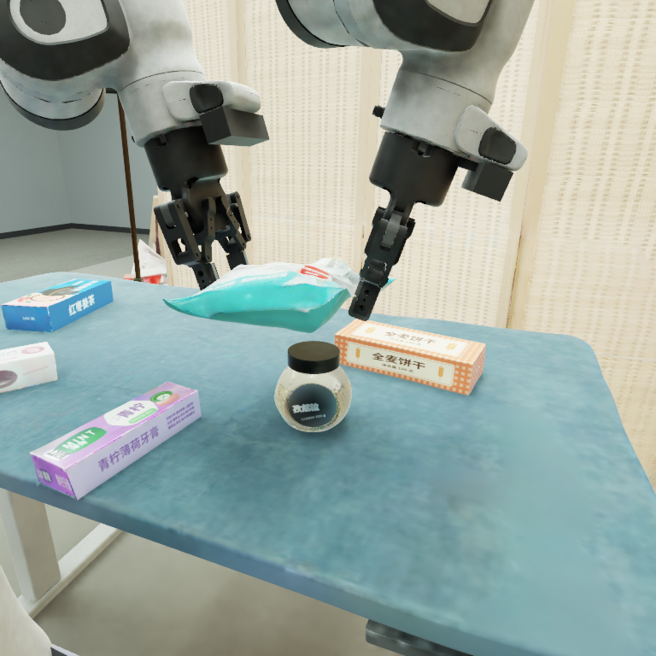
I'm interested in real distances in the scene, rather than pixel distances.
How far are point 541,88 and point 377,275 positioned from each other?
945mm

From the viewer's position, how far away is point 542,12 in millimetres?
1047

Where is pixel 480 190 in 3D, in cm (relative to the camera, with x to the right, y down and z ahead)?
(12.9, -11.6, 39.6)

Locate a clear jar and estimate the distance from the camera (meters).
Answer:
[318,413], 0.565 meters

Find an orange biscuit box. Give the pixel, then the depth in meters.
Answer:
[399,346], 0.716 meters

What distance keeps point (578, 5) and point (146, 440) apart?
1.23m

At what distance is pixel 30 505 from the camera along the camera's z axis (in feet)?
3.75

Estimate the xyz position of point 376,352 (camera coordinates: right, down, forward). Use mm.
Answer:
(76, 38, 735)

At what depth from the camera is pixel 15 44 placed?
37.7cm

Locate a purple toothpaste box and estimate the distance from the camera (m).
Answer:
(125, 441), 0.504 m

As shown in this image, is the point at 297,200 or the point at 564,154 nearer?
the point at 564,154

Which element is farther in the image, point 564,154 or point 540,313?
point 540,313

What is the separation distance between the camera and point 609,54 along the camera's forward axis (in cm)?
104.7

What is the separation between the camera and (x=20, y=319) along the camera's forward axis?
884mm

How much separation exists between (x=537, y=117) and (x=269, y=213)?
907 millimetres

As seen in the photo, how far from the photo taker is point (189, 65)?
0.45m

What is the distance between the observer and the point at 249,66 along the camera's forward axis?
155.7cm

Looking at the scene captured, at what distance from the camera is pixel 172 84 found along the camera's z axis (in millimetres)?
430

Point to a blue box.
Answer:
(49, 312)

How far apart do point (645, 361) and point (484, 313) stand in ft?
1.44

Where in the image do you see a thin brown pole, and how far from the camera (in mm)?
(125, 153), 1607 mm

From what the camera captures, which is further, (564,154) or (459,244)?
(459,244)
